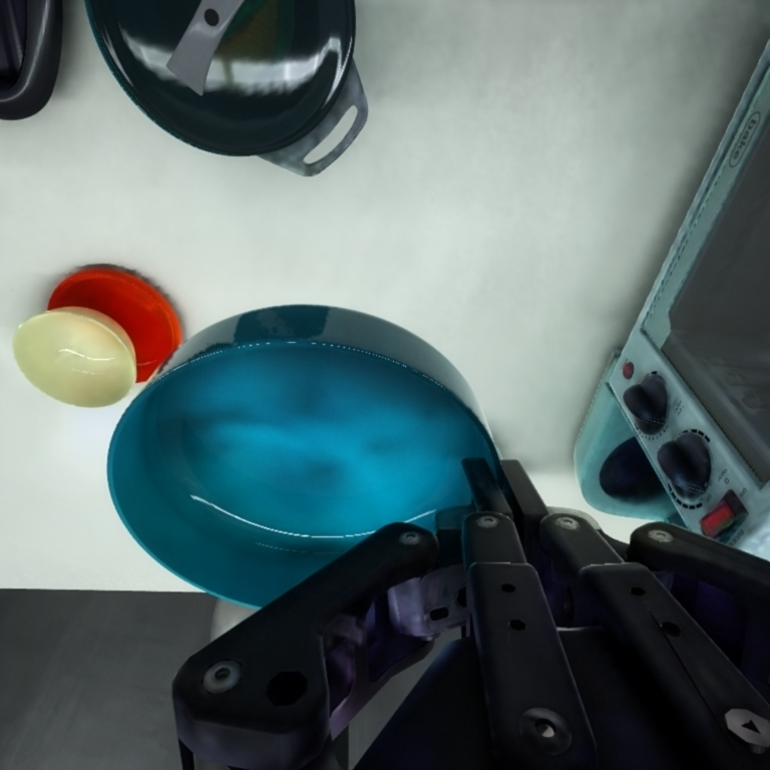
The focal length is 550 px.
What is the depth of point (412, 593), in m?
0.114
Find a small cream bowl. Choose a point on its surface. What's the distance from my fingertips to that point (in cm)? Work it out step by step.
Where the fingertips would meet: at (488, 488), depth ≈ 16.8 cm
Small cream bowl: at (56, 360), depth ≈ 40.9 cm
Ahead = object depth − fingertip depth = 40.9 − 16.8 = 24.1 cm
Right of the fingertips ≈ -27.8 cm
Down from the fingertips ≈ -5.0 cm
Total distance = √(ahead² + right² + down²) = √(24.1² + (-27.8)² + (-5.0)²) = 37.1 cm
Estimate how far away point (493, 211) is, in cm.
36.5
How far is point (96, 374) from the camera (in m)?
0.421
